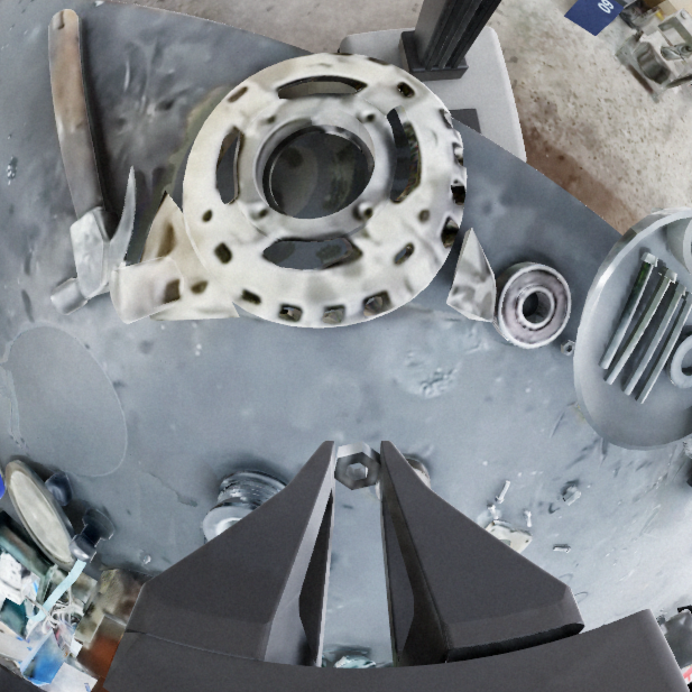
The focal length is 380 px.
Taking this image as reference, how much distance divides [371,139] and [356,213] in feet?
0.101

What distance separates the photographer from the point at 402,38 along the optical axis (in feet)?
2.322

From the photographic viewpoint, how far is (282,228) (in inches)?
5.25

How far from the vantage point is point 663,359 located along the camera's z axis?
5.35 inches

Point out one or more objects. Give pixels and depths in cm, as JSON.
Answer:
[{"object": "silver nut", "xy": [357, 453], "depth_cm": 10.5}, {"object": "long silver bolt", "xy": [628, 314], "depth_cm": 13.3}, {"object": "alternator housing", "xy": [273, 116], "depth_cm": 12.7}, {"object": "ball bearing", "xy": [546, 288], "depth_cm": 17.8}]

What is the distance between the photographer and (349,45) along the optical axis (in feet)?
2.566

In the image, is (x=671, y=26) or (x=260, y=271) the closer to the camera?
(x=260, y=271)

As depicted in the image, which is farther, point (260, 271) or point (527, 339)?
point (527, 339)

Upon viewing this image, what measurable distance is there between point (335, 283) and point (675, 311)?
0.165m

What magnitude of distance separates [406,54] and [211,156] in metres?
0.892

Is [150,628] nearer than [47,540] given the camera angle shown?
Yes

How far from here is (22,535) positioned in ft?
0.929

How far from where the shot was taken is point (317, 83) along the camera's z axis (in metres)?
0.152

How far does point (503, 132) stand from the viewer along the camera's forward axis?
2.754 feet

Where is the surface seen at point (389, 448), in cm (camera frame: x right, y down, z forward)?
(1.2, 2.8, 10.1)

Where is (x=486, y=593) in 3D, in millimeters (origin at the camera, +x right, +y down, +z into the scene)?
(18, 33, 40)

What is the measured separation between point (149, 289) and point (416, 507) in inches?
4.91

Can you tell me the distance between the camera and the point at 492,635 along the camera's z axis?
3.3 centimetres
